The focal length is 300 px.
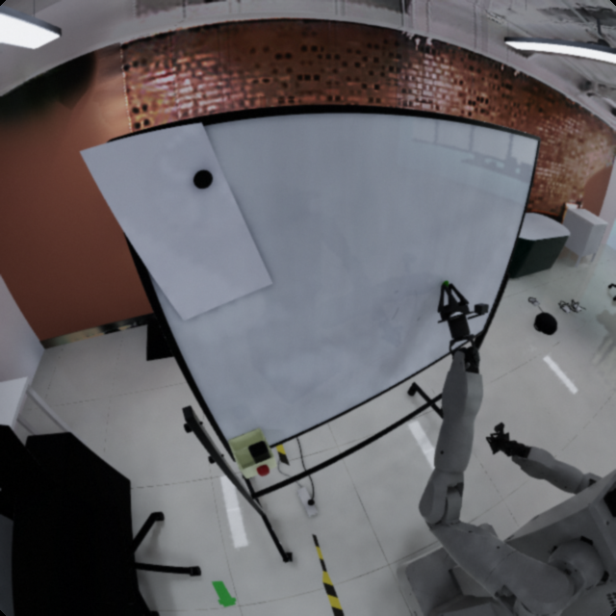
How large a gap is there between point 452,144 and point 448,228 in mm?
221

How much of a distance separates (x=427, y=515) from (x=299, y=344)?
1.932 feet

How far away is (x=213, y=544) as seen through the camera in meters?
1.200

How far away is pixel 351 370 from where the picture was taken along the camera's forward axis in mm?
829

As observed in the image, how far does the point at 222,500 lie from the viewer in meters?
1.417

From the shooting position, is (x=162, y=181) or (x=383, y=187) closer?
(x=162, y=181)

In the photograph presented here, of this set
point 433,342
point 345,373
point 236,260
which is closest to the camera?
point 236,260

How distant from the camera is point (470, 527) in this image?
1.774 ft

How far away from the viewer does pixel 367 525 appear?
4.236ft

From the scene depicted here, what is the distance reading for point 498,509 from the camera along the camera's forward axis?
1.223 metres

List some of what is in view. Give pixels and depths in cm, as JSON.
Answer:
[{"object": "small pale green box", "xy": [244, 465], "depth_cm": 77.8}, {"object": "paper sheet", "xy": [179, 225], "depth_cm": 38.9}, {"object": "whiteboard stand", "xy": [393, 220], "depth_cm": 58.7}]

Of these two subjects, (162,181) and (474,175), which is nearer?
(162,181)

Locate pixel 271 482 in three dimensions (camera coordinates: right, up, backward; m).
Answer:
(-0.210, -1.015, -1.515)

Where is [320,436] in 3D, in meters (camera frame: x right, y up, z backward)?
(0.076, -0.809, -1.752)

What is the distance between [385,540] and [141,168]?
5.880 ft

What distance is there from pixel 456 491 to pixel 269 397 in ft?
1.933

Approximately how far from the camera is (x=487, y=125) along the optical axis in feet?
1.794

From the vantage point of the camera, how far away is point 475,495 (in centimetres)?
132.9
